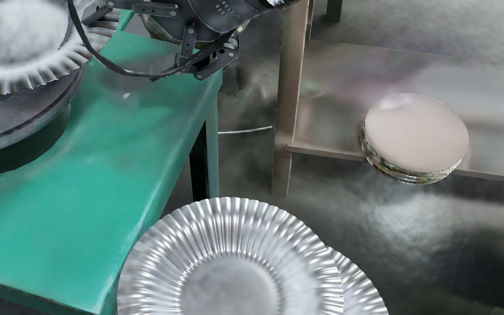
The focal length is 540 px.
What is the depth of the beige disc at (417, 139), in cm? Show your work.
Physical span: about 22.7 cm
Edges: (364, 122), (463, 155)
Apparent span = sqrt((463 - 364)^2 + (155 - 122)^2) = 104 px
Depth = focal length * physical span / apparent span = 540 * 22.7 / 104 = 117.9 cm
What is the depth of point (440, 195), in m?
1.475
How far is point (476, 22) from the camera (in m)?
1.909
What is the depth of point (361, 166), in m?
1.532
